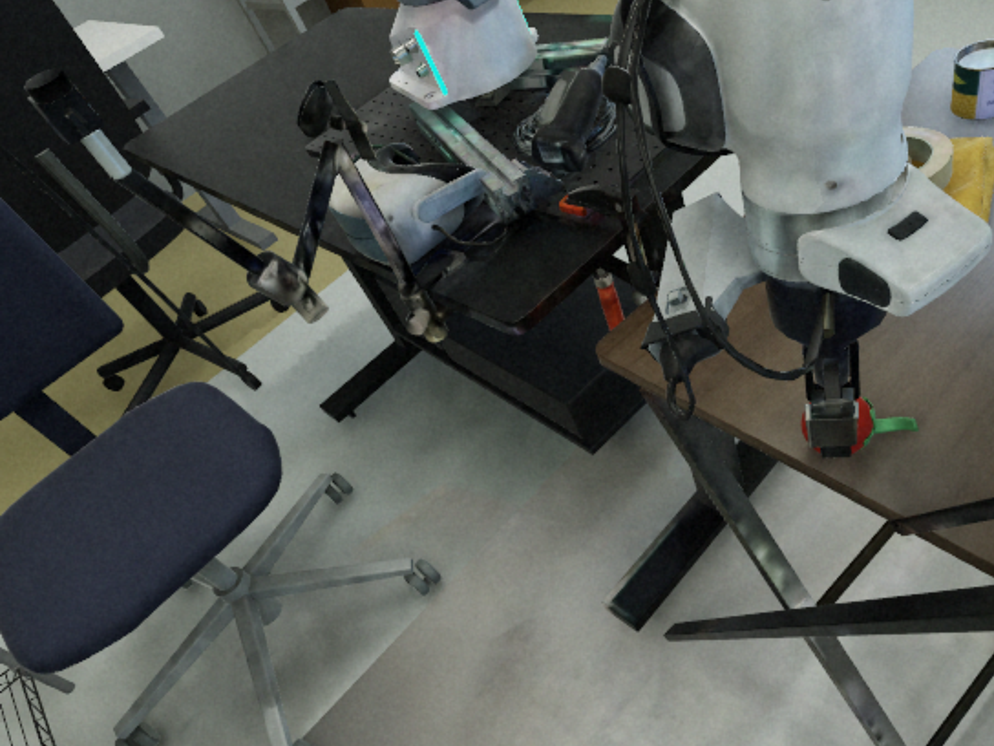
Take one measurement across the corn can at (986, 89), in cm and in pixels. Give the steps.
Real size: about 8.7 cm
Edges: (984, 118), (990, 38)
Size in pixels = sqrt((990 - 984)^2 + (118 - 38)^2) = 80 px
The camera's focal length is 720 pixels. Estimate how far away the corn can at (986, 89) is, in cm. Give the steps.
Distance = focal length * real size / size in pixels = 720 * 8.7 / 80 = 78.3 cm
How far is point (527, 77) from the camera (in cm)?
97.5
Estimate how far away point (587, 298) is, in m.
1.51
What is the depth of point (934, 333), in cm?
61.2
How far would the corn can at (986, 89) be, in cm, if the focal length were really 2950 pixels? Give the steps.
Distance = focal length * real size / size in pixels = 2950 * 8.7 / 80 = 320.8 cm
